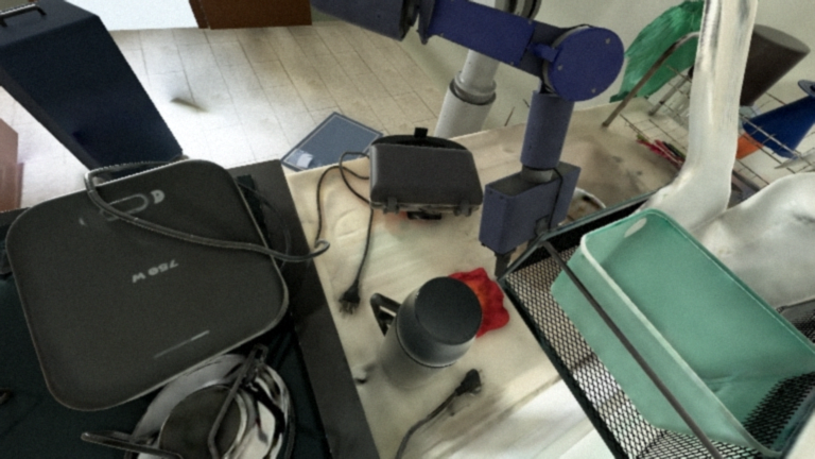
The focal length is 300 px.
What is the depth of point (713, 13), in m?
0.198
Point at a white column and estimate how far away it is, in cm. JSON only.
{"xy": [721, 65], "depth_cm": 20.5}
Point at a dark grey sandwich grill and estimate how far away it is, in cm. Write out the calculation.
Position in the image: (434, 179)
Edges: (369, 175), (477, 173)
Apparent size = sqrt((477 - 369)**2 + (175 - 173)**2) = 108 px
Actual size ~ 21.6 cm
Depth = focal length * actual size / apparent size = 300 * 21.6 / 108 = 60.0 cm
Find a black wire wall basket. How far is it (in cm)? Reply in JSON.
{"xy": [552, 242], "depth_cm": 21.0}
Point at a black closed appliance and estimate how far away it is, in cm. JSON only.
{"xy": [194, 300], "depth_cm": 29.4}
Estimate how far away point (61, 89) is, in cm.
108.8
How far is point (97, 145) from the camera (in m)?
1.264
